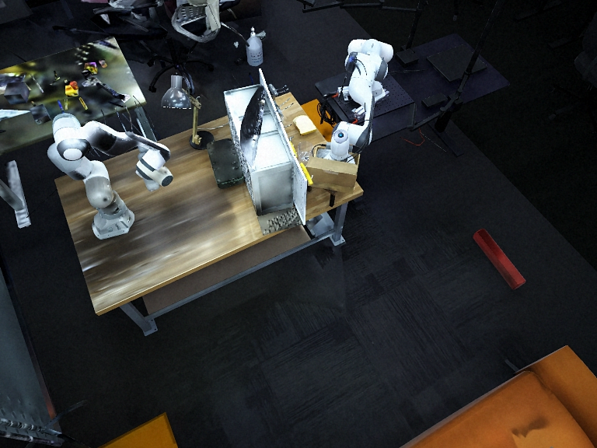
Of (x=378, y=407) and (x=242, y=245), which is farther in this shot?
(x=378, y=407)

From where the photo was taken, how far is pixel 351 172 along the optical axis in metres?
2.011

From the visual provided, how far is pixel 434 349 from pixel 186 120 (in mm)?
2702

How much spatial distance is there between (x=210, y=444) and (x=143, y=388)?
533mm

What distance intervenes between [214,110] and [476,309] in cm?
265.4

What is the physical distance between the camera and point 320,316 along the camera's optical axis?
285.7 centimetres

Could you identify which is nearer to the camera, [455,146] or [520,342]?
[520,342]

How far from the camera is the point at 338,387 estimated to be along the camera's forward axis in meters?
2.632

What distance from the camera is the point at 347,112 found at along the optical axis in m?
2.729

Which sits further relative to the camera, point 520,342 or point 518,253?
point 518,253

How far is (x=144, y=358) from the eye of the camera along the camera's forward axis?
2708 millimetres

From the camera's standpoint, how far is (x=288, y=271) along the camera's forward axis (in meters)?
3.024

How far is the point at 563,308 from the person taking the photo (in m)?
2.905

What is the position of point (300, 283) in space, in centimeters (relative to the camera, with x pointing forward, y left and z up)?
(297.7, -1.3, -41.2)

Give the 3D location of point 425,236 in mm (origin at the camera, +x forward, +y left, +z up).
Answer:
(3175, -938, -95)

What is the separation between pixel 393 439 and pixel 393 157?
6.879 ft

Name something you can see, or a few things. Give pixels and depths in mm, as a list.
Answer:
- desk lamp (196,139): 2551 mm
- dark green case (228,169): 2451 mm
- peg board (272,190): 2227 mm
- brown cardboard box (333,174): 2076 mm

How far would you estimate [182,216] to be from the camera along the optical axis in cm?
237.7
